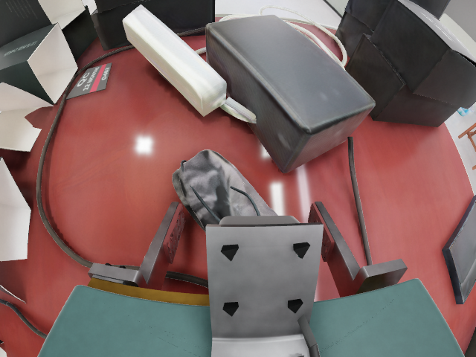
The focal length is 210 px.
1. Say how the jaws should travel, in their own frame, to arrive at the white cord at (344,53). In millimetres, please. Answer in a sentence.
In the end effector's own frame, reaching the white cord at (344,53) takes a move of 157 mm right, 138 mm up and 203 mm forward.
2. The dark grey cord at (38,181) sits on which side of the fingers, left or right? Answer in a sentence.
To grasp the dark grey cord at (38,181), the jaws have to slide left.
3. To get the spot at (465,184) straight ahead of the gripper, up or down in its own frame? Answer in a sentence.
For pointing at the spot at (465,184), the required vertical shift in gripper coordinates is down.
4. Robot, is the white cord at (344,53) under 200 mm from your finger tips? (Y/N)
N
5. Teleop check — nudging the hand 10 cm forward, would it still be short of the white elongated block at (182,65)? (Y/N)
N
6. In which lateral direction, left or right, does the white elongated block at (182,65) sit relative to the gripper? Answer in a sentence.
The white elongated block at (182,65) lies to the gripper's left.
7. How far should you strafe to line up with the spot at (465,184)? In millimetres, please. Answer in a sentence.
The lateral shift required before the jaws line up with the spot at (465,184) is 377 mm right.
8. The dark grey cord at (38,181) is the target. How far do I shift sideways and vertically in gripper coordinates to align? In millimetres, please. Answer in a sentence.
To line the gripper up with the dark grey cord at (38,181) in its own frame, it should move 209 mm left and 15 mm up.
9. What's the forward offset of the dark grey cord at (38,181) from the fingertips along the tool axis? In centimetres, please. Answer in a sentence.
Along the tool axis, the dark grey cord at (38,181) sits beyond the tool tip by 1.5 cm.
